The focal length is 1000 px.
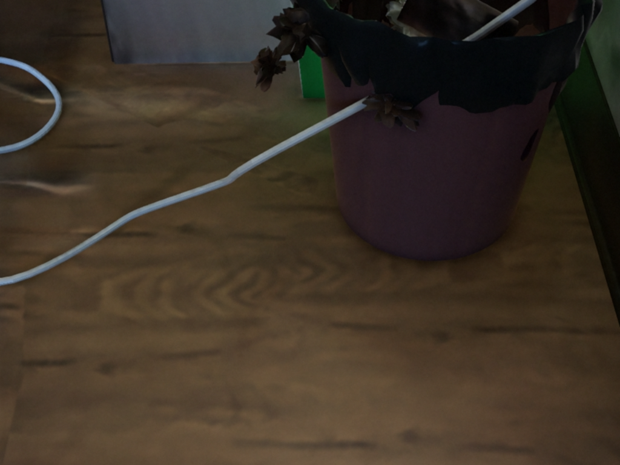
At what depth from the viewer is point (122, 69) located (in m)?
1.058

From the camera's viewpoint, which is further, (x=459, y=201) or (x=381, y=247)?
(x=381, y=247)

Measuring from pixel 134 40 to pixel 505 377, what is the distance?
52.9cm

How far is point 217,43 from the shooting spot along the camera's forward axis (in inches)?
41.29

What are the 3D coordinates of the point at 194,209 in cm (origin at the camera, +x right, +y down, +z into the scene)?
(-10.6, -2.1, 91.5)

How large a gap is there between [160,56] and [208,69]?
53 millimetres

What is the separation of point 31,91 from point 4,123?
5.4cm

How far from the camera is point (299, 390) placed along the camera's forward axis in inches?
30.59

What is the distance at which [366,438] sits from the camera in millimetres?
747

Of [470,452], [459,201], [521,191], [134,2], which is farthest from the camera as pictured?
[134,2]

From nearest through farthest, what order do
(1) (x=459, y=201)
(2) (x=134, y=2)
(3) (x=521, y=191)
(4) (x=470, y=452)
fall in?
(4) (x=470, y=452), (1) (x=459, y=201), (3) (x=521, y=191), (2) (x=134, y=2)

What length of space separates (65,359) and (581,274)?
1.437 feet

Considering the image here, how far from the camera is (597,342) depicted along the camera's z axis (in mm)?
807

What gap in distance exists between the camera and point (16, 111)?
1012mm

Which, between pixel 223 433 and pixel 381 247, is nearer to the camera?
pixel 223 433

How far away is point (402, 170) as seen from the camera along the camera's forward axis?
78.2cm

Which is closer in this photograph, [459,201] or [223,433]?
[223,433]

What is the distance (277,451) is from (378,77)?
28.4 centimetres

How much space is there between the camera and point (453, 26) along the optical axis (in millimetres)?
729

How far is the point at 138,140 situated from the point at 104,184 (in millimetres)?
67

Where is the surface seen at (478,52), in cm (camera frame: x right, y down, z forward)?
(11.4, -12.1, 67.4)

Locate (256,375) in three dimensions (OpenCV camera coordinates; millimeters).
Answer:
(-42, 113, 787)

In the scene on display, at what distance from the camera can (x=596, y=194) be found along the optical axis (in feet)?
2.957
